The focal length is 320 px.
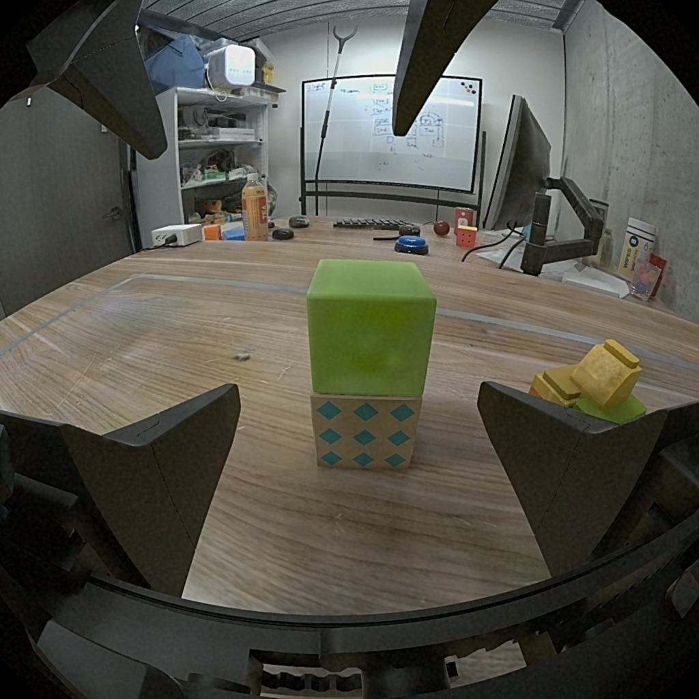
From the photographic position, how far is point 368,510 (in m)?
0.158

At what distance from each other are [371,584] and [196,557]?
0.286ft

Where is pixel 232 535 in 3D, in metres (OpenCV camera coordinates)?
(-0.061, 0.097, 0.140)

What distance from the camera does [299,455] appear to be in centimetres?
19.0

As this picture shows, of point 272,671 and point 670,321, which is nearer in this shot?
point 272,671

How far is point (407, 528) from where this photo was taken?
0.485ft

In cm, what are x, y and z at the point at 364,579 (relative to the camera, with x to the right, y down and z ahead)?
(0.7, 10.8, 12.4)

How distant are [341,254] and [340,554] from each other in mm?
539

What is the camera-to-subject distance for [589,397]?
0.498ft

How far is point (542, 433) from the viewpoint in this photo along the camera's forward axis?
0.244 ft

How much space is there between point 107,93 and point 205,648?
13.5 cm

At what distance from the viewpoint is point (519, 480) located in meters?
0.083

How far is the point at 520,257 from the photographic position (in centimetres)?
83.5

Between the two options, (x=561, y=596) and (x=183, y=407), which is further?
(x=183, y=407)

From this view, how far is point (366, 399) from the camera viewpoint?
0.154 m

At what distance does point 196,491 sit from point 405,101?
0.123 metres

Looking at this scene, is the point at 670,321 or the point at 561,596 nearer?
the point at 561,596
